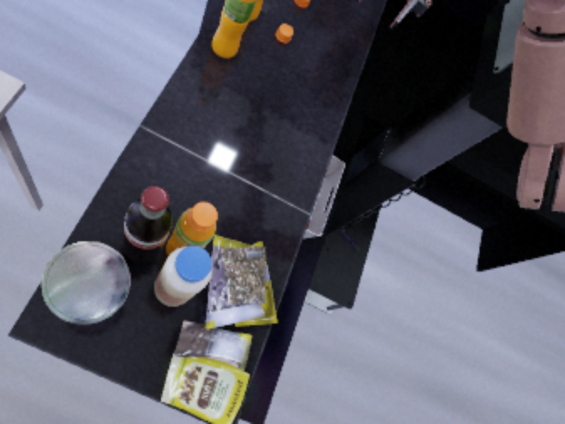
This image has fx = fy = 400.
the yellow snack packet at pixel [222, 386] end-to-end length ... 110 millimetres
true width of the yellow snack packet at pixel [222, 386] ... 71 millimetres
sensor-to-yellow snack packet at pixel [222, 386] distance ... 532 millimetres
